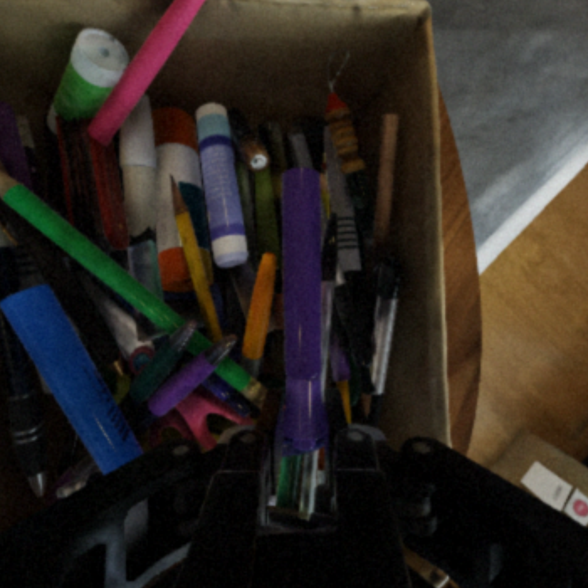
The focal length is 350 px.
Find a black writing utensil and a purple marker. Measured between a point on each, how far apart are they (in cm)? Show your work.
Black writing utensil: at (57, 273), depth ≈ 15.8 cm
Purple marker: at (299, 222), depth ≈ 15.5 cm
Difference across the image ≈ 11.1 cm
Depth difference = 15.8 - 15.5 = 0.3 cm
Total distance = √(difference across the image² + depth difference²) = √(11.1² + 0.3²) = 11.1 cm
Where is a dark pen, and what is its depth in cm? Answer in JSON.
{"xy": [29, 429], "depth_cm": 16.1}
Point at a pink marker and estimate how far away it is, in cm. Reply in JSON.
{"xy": [108, 121], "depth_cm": 16.7}
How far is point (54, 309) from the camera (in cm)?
15.0
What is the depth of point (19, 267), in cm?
15.9
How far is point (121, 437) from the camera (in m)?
0.15
